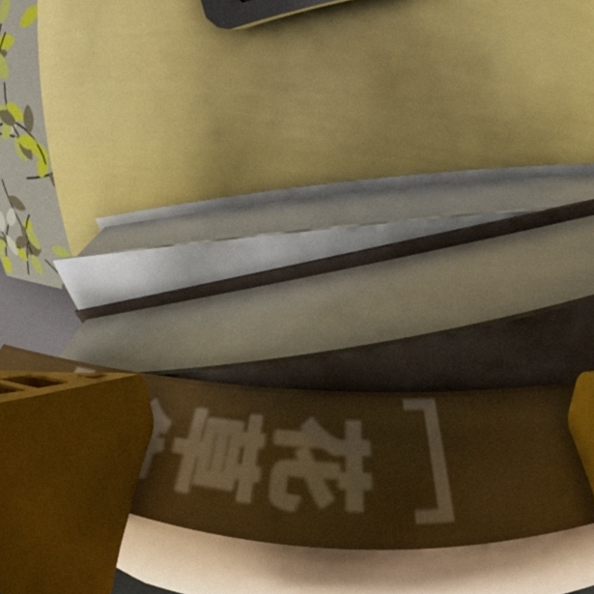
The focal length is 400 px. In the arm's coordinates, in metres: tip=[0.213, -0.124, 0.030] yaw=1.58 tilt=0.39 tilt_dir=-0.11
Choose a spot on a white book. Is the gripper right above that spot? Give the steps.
White book: pixel (355, 220)
Where the gripper would land: (366, 373)
Error right in the image ≈ -0.004 m
Error up in the image ≈ 0.010 m
Image right, in the arm's axes = (cos(yaw), sin(yaw)) = (cos(1.58), sin(1.58)) = (-0.009, 1.000)
Image up, in the arm's axes = (-sin(yaw), cos(yaw)) = (-1.000, -0.009)
Move = error right · image right + error up · image up = -0.004 · (-0.009, 1.000) + 0.010 · (-1.000, -0.009) = (-0.010, -0.004) m
Target = tip + move = (0.213, -0.124) + (-0.010, -0.004) = (0.203, -0.128) m
Length of the move = √((-0.010)² + (-0.004)²) = 0.011 m
Lined up (within 0.02 m)? 0.011 < 0.02, so yes
